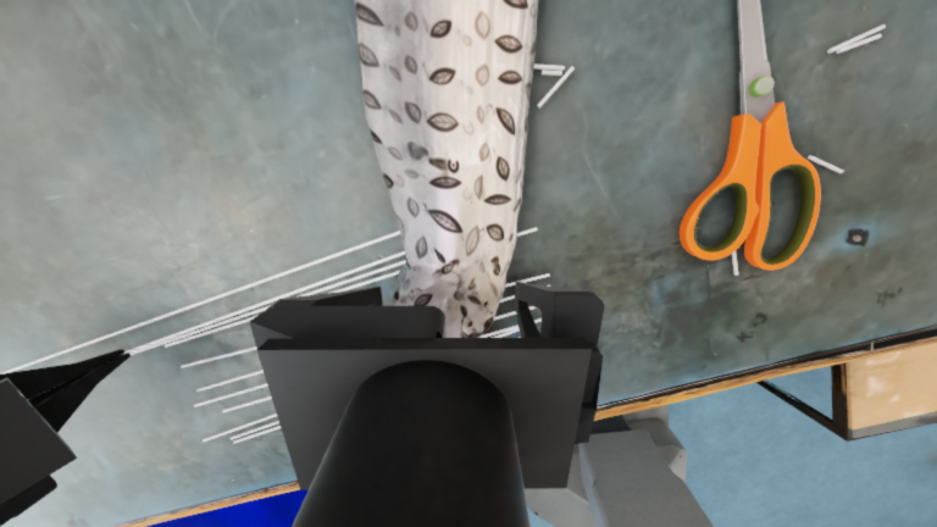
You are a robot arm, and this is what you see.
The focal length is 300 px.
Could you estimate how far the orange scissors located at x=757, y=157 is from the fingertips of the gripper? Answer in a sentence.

Right now, the orange scissors are 8.1 inches from the gripper tips.

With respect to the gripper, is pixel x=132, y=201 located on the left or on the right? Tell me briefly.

To center on pixel x=132, y=201, the arm must translate left.

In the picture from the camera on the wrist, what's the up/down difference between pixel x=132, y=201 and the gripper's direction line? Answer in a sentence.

Viewed through the wrist-mounted camera, pixel x=132, y=201 is displaced vertically from the gripper's boresight by 2.1 inches up.

